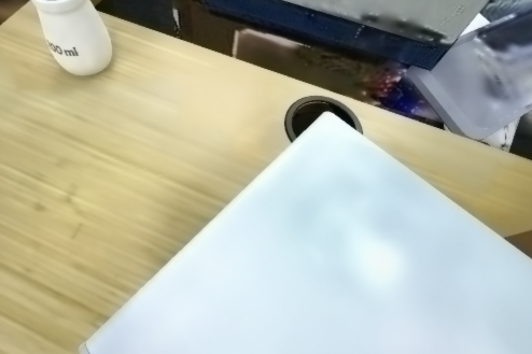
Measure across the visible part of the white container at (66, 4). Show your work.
Actual span ≈ 6.1 cm
Edge pixels: (45, 35), (95, 10)
Apparent span = √((95 − 45)² + (35 − 10)²) = 56 px
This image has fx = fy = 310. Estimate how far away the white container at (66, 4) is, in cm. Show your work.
Distance from the camera = focal length × actual span ÷ apparent span = 310 × 6.1 ÷ 56 = 33.8 cm
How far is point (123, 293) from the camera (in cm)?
27.3
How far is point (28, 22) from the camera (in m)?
0.43
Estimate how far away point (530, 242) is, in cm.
21.8
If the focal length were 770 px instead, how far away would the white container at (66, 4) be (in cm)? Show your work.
Distance from the camera = focal length × actual span ÷ apparent span = 770 × 6.1 ÷ 56 = 83.9 cm
